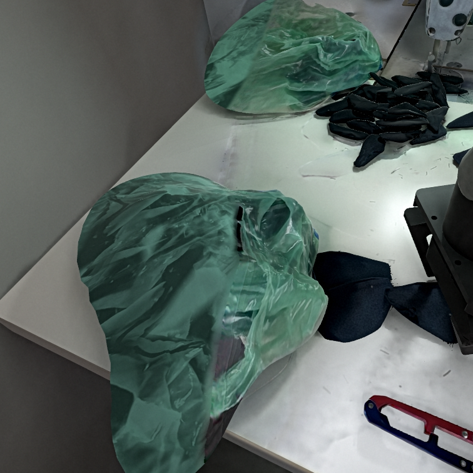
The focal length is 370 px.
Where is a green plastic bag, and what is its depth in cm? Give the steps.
Pixel: (289, 33)
Endpoints: (209, 57), (380, 51)
Span in pixels = √((380 - 209)² + (57 - 51)²) = 171 px
Real span ≈ 26.5 cm
Distance from the camera = focal length × real span / span in pixels = 370 × 26.5 / 171 = 57.3 cm
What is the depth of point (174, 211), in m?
0.337
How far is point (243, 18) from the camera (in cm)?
64.1
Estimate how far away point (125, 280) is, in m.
0.307
